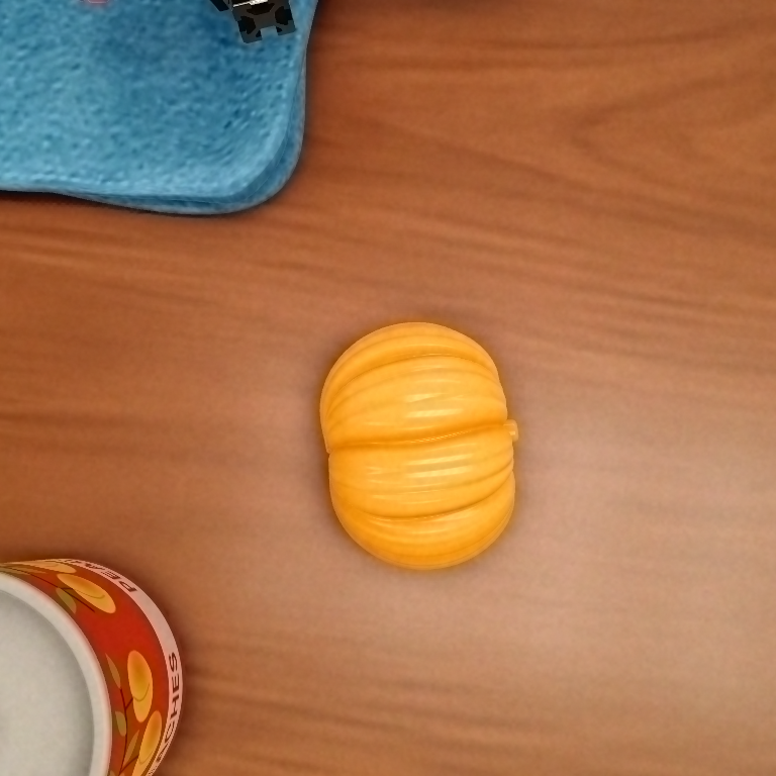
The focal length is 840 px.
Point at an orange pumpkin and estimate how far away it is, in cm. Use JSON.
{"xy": [439, 448], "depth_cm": 18.7}
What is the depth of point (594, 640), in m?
0.207
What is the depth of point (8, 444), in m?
0.220
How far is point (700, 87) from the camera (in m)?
0.231
